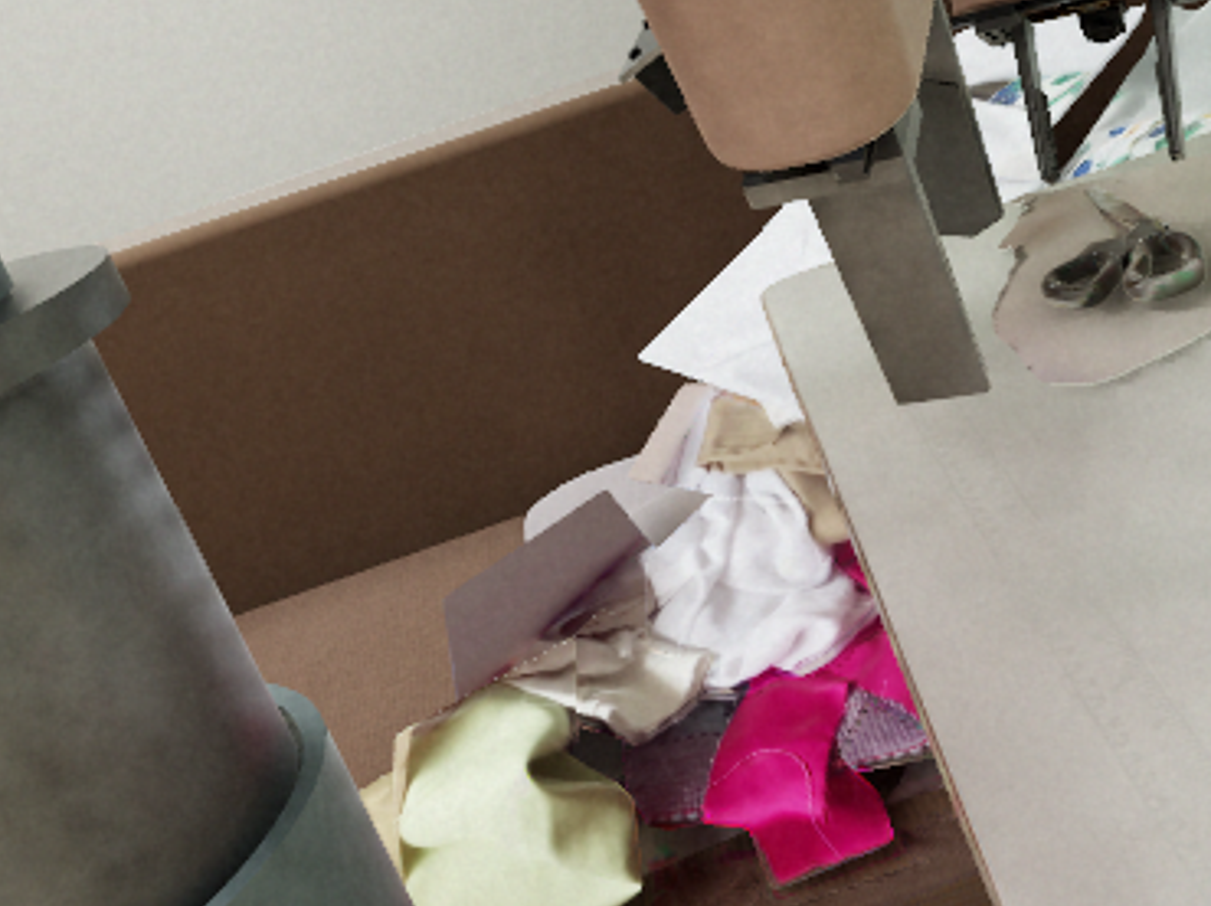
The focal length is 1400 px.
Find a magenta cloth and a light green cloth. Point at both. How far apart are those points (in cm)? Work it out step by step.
Magenta cloth: at (810, 724), depth ≈ 103.5 cm
Light green cloth: at (564, 825), depth ≈ 97.0 cm
Gap across the image ≈ 17.7 cm
Depth gap = 103.5 - 97.0 = 6.5 cm
Distance = √(gap across the image² + depth gap²) = √(17.7² + 6.5²) = 18.9 cm
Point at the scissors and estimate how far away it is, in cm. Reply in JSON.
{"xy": [1117, 256], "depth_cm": 73.8}
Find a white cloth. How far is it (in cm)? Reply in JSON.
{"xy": [705, 587], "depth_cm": 119.0}
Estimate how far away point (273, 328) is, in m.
1.66
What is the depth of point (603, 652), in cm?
115.6
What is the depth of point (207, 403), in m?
1.67
